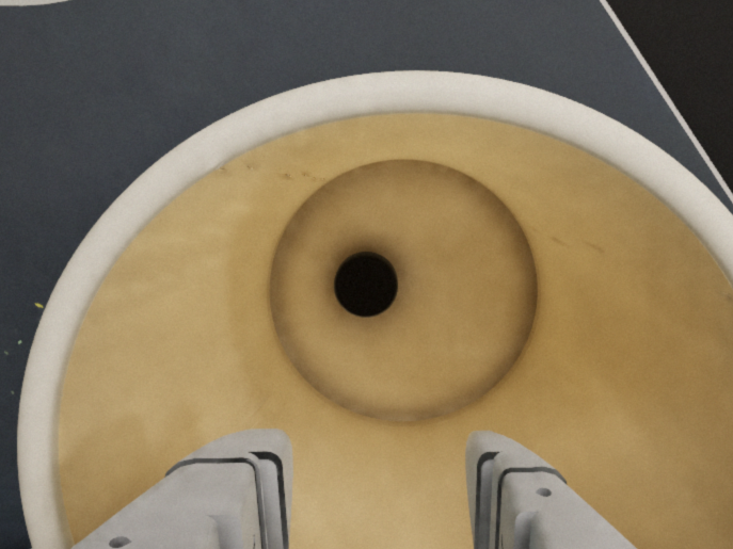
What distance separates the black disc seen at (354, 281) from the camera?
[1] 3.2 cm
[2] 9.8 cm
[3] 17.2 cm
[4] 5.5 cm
3
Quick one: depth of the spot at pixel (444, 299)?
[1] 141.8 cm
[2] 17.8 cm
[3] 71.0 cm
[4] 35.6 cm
2
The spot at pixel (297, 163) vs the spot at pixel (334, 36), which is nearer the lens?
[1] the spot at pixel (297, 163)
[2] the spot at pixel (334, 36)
1
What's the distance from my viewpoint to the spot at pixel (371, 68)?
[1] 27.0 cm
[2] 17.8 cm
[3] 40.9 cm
2
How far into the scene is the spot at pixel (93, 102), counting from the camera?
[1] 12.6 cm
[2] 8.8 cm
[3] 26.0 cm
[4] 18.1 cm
4
